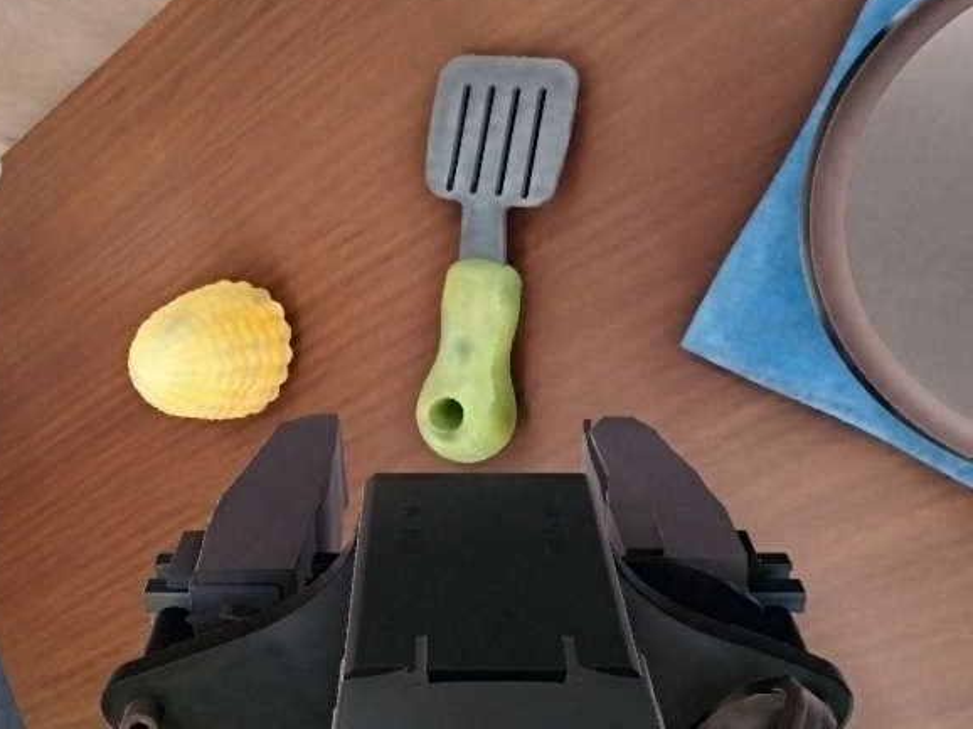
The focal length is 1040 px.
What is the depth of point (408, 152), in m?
0.25
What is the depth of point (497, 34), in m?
0.24
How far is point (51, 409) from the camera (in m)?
0.32
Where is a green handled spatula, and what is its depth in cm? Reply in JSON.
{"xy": [478, 287], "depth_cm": 23.1}
